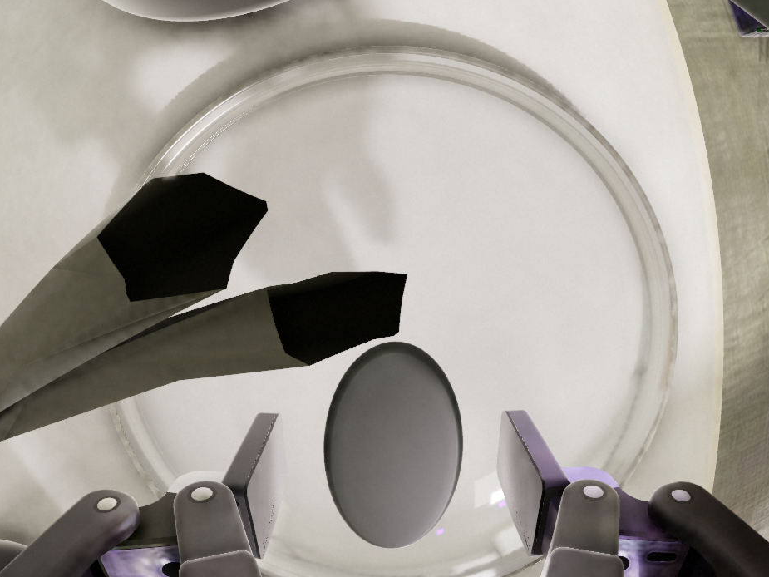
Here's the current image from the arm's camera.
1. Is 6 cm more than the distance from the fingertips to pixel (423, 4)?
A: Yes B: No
B
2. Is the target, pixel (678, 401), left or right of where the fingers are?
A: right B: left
A
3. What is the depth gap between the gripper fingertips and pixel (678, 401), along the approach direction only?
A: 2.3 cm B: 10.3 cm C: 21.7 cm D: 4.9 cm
D
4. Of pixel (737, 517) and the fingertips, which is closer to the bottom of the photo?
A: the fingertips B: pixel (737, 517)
B
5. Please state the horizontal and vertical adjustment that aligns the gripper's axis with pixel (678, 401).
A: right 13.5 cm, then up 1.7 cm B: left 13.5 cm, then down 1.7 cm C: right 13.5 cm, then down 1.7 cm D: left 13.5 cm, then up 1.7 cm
C
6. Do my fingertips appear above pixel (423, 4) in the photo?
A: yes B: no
B
